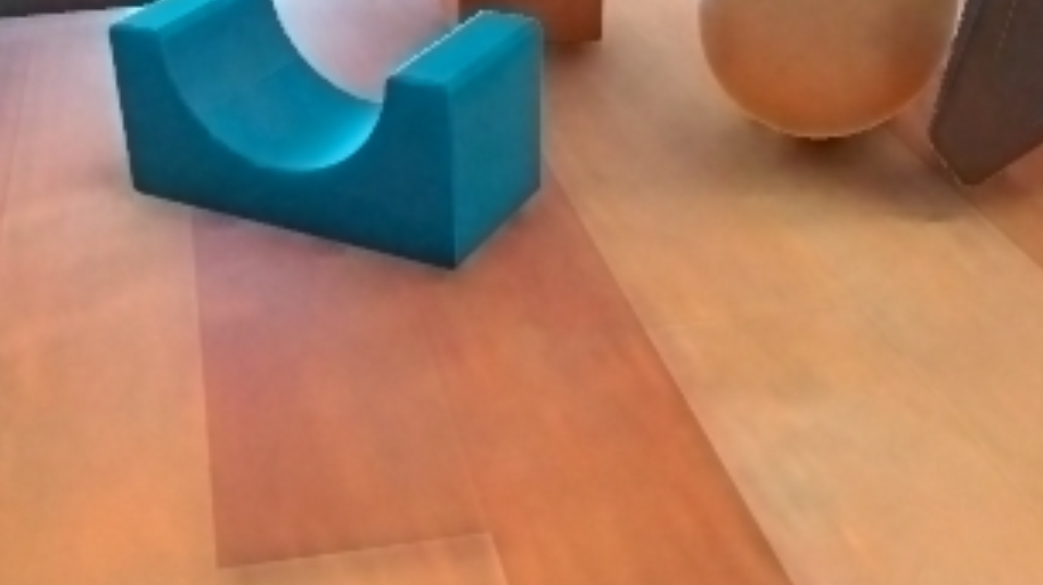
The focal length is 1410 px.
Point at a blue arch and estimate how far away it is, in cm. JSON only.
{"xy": [453, 104], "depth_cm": 19.2}
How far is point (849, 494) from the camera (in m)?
0.161
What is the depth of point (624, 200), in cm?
22.5
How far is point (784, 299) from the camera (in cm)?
19.7
